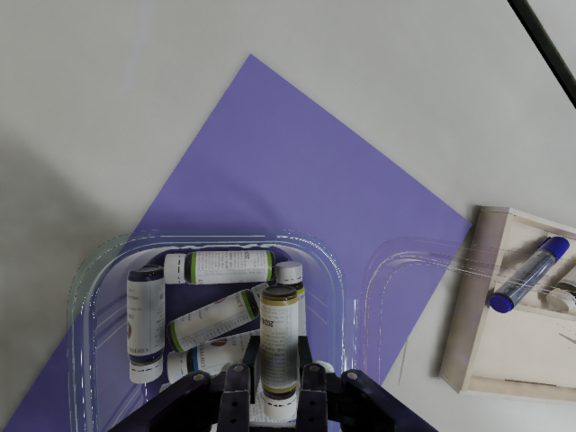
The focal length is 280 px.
The distance from the camera to the navy banded bottle at pixel [152, 327] comes out to 0.191 meters.
The scene depth at the green banded bottle at pixel [220, 320] is 0.200 meters.
A straight line from the navy banded bottle at pixel [152, 327] to the green banded bottle at pixel [220, 320] would be 0.045 meters long.
